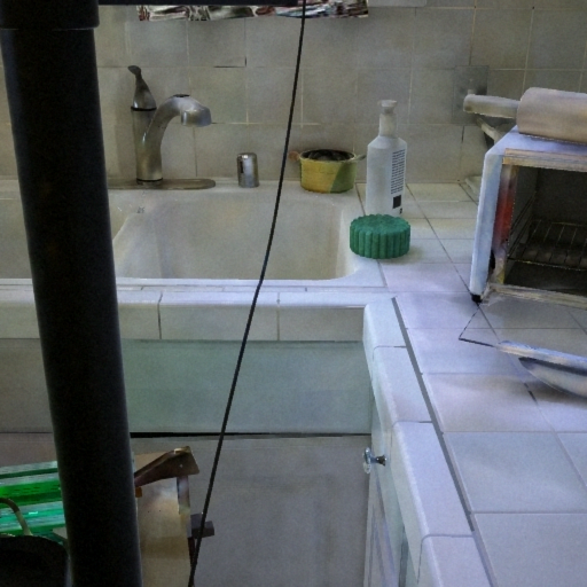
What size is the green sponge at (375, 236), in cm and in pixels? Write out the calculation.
Real span ≈ 9.2 cm
Opposite edges: (349, 236), (410, 236)
Apparent span = 410 - 349 = 61 px
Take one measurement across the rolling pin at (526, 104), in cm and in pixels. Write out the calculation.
Real span ≈ 5.8 cm
Opposite edges: (523, 135), (529, 88)
Apparent span = sqrt((529 - 523)^2 + (135 - 88)^2) = 47 px
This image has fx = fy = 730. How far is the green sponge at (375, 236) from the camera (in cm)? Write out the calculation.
Depth = focal length * real span / apparent span = 730 * 9.2 / 61 = 110.1 cm
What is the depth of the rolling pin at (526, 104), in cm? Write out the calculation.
Depth = focal length * real span / apparent span = 730 * 5.8 / 47 = 90.1 cm
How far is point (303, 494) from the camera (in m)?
1.081
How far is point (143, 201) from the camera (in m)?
1.413
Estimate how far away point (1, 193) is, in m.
1.426
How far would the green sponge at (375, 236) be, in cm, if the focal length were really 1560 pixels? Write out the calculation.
Depth = focal length * real span / apparent span = 1560 * 9.2 / 61 = 235.3 cm
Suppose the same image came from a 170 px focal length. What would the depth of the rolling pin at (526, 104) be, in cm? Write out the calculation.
Depth = focal length * real span / apparent span = 170 * 5.8 / 47 = 21.0 cm
